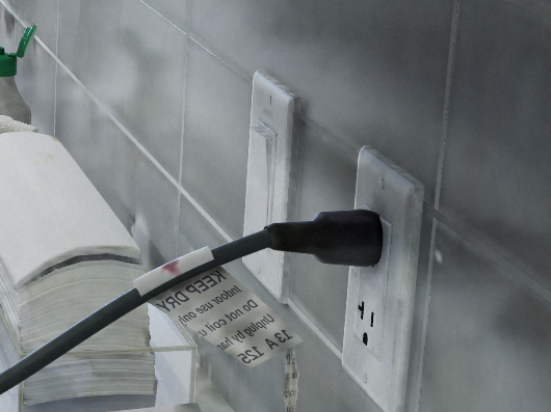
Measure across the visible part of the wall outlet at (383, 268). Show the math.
Actual size ~ 11.3 cm
Endpoints: (373, 399), (392, 161)
Apparent size = sqrt((392 - 373)**2 + (399 - 161)**2) = 239 px
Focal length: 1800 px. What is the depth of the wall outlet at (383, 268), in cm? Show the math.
Depth = focal length * actual size / apparent size = 1800 * 11.3 / 239 = 85.1 cm
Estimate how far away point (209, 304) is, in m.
0.81
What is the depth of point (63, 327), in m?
1.07
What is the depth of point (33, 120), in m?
1.64
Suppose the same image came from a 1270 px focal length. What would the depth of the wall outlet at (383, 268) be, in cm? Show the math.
Depth = focal length * actual size / apparent size = 1270 * 11.3 / 239 = 60.0 cm
